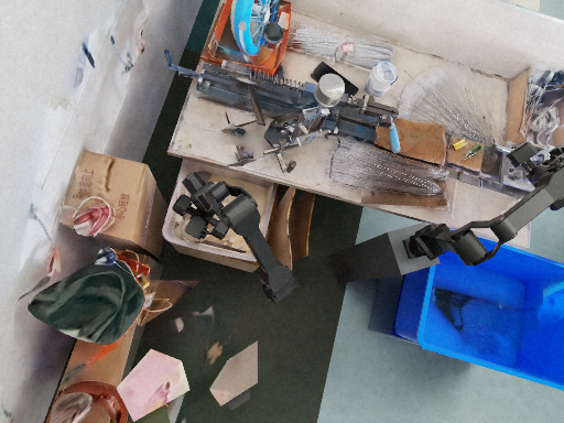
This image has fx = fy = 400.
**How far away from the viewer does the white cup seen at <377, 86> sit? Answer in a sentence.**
It's about 4.2 ft away.

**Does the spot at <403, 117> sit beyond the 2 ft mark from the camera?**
yes

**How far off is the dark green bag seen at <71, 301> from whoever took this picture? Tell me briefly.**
Depth: 3.6 ft.

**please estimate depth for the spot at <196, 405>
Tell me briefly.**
5.6 ft.

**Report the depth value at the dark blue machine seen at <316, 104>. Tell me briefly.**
Estimated at 4.0 ft.

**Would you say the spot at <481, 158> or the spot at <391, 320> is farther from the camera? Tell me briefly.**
The spot at <391, 320>, by depth.

